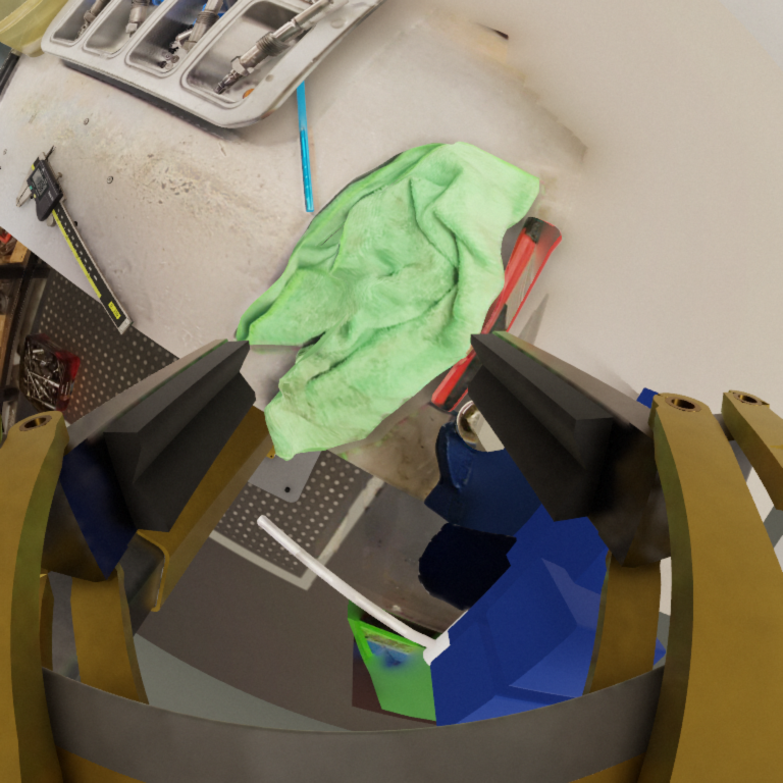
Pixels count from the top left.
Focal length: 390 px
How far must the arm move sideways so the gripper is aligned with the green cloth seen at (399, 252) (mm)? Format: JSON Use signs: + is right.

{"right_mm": 24}

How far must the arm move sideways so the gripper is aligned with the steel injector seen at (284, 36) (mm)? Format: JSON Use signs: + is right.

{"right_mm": -57}

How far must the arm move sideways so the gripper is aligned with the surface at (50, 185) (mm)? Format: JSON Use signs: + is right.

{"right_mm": -296}

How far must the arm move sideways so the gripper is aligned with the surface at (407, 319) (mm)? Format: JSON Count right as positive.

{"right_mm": 29}

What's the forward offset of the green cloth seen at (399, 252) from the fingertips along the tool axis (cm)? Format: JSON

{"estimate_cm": 13.4}

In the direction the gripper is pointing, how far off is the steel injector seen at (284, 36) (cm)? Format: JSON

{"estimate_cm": 14.1}

